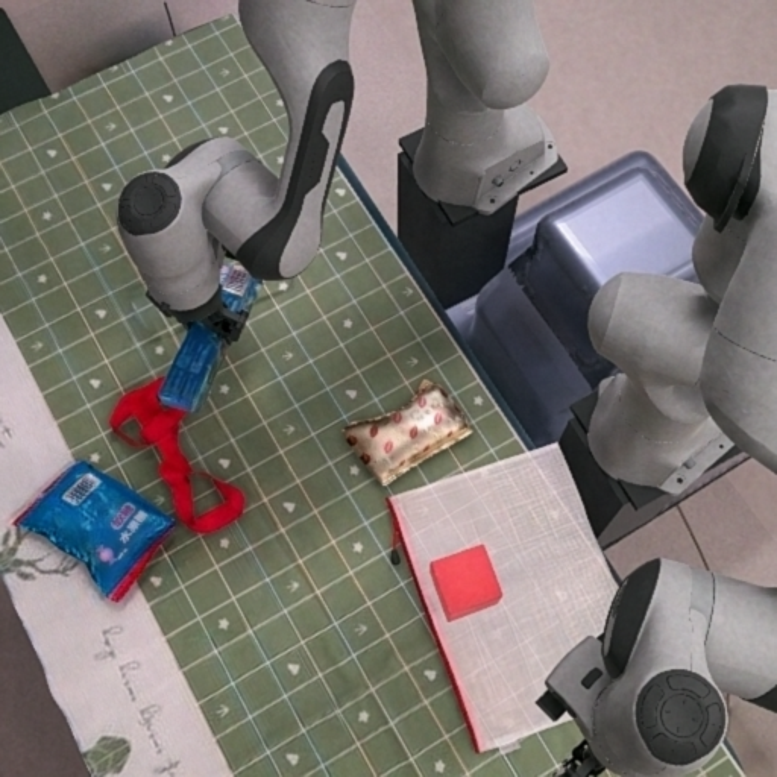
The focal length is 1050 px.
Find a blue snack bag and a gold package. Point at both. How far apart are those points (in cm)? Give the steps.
Blue snack bag: pixel (105, 534), depth ≈ 138.1 cm
Gold package: pixel (427, 415), depth ≈ 144.9 cm
Gap in the image plane ≈ 45.3 cm
Depth gap = 144.9 - 138.1 = 6.8 cm
Distance = √(gap in the image plane² + depth gap²) = √(45.3² + 6.8²) = 45.8 cm
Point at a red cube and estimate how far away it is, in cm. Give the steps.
Position in the image: (478, 589)
Opposite edges: (454, 554), (476, 611)
Span in the image = √((476 - 454)² + (611 - 554)²) = 61 px
Actual span ≈ 7.9 cm
Distance from the camera = focal length · actual span / span in the image = 1050 · 7.9 / 61 = 136.0 cm
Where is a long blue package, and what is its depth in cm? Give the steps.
Position in the image: (176, 390)
Opposite edges: (174, 359), (213, 378)
Span in the image = √((213 - 174)² + (378 - 359)²) = 43 px
Actual span ≈ 5.7 cm
Distance from the camera = focal length · actual span / span in the image = 1050 · 5.7 / 43 = 139.2 cm
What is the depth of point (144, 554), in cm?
138.9
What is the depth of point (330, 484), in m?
1.44
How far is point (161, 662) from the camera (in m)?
1.35
